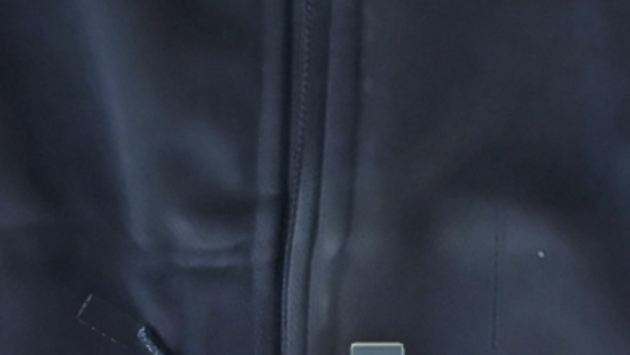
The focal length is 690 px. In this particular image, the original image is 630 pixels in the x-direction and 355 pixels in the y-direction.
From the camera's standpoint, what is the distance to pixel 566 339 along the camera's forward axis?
0.149 m

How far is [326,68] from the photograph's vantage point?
156 mm

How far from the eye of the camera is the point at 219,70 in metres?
0.166

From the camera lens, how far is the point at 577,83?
0.157 meters

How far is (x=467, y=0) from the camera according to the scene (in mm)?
156

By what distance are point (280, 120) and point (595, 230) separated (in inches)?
3.00

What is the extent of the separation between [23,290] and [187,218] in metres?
0.038

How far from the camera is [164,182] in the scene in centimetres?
16.5

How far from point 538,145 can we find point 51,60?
11.2 centimetres

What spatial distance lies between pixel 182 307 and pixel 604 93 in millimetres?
111

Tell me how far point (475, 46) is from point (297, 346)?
0.079 metres

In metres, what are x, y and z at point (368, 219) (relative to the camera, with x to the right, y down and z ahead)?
(0.012, 0.009, 0.151)

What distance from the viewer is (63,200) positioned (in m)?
0.158

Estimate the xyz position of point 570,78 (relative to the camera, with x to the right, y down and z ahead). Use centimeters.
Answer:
(5.9, -2.3, 15.8)

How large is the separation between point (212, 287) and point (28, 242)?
4.1cm

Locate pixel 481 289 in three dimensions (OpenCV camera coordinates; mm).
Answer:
(38, 25, 153)

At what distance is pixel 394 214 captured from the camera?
5.98 inches

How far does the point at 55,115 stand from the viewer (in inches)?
6.33
